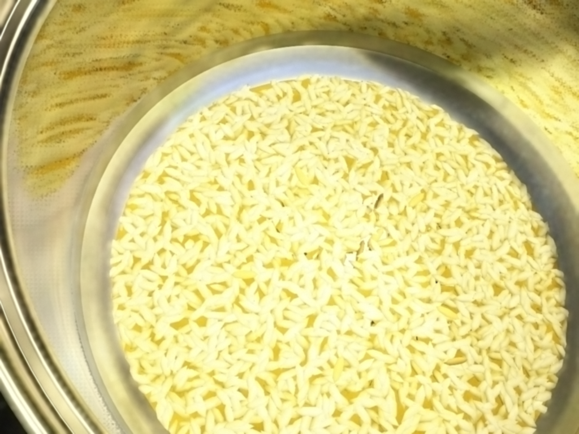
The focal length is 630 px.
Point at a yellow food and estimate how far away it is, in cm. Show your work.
Location: (394, 259)
Opposite edges: (364, 251), (422, 310)
Apparent span = sqrt((422 - 364)^2 + (310 - 251)^2) = 83 px
True span ≈ 2.5 cm
Distance = focal length * true span / apparent span = 630 * 2.5 / 83 = 19.0 cm
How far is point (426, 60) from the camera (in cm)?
21.8
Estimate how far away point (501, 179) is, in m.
0.216
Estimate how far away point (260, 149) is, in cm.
20.4
